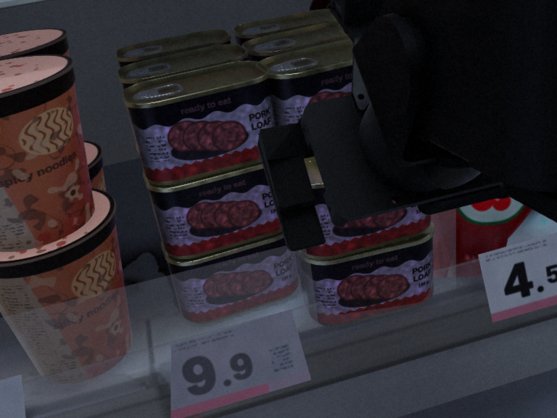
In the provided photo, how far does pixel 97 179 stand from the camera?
1.638 feet

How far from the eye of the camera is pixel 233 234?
0.437 metres

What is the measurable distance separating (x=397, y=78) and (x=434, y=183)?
6.7 cm

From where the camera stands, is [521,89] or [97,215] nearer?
[521,89]

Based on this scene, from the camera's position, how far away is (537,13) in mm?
162

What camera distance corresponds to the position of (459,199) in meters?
0.325

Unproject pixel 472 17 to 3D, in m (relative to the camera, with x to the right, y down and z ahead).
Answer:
(0.058, -0.057, 0.184)

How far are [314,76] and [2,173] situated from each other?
19.8cm

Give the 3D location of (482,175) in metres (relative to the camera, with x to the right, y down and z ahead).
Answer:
(0.104, -0.017, 0.312)

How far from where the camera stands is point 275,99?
0.410 metres

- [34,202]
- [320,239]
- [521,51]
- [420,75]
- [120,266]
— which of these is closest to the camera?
[521,51]

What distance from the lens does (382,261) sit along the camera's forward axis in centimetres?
42.1

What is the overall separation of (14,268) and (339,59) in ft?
0.822

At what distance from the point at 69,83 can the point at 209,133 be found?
91 millimetres

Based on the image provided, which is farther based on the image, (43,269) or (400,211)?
(400,211)

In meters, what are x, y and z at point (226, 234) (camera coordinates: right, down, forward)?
(-0.037, 0.018, 0.436)

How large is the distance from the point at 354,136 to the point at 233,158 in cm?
12.2

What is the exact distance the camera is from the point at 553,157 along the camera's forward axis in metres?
0.174

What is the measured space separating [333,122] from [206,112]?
110mm

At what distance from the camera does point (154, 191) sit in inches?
16.26

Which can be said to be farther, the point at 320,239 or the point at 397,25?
the point at 320,239

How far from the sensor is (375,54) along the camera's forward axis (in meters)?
0.241

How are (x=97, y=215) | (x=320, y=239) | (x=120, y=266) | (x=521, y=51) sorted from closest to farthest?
(x=521, y=51)
(x=320, y=239)
(x=97, y=215)
(x=120, y=266)
